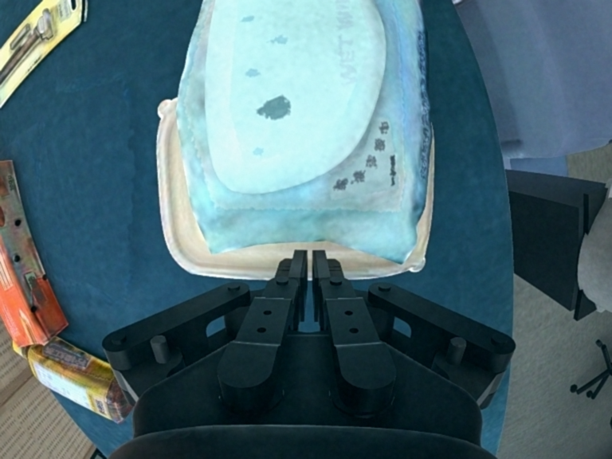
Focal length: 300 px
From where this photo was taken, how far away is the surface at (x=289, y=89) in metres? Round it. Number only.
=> 0.11
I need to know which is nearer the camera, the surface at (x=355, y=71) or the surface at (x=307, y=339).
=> surface at (x=307, y=339)
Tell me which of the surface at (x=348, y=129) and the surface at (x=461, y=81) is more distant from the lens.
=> surface at (x=461, y=81)
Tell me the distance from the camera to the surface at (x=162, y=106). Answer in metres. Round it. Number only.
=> 0.18
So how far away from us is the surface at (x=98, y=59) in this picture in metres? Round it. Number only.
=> 0.21
